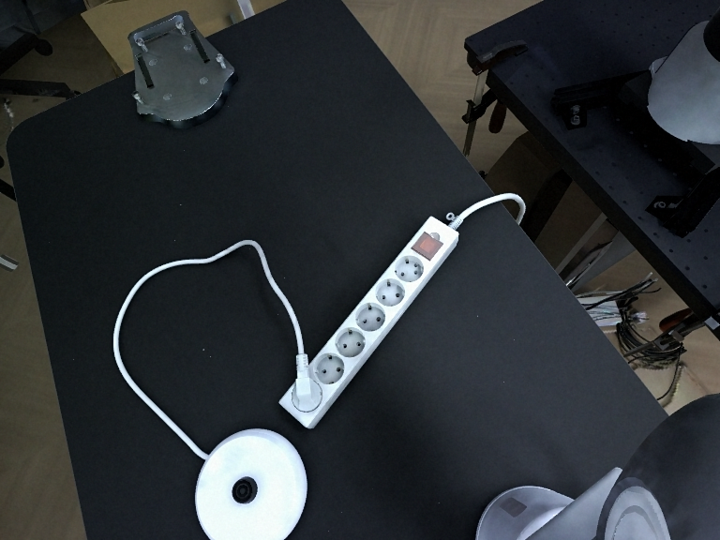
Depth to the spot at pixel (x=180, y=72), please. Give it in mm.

Depth: 795 mm.

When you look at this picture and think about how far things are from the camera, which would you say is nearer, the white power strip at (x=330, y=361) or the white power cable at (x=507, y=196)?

The nearer one is the white power strip.

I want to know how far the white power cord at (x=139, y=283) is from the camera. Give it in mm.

Around 653 mm.

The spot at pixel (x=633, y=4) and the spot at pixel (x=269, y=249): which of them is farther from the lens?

The more distant is the spot at pixel (x=633, y=4).

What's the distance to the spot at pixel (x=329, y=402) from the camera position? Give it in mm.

About 537 mm from the camera.

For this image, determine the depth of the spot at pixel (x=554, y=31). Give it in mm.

That's 758 mm.

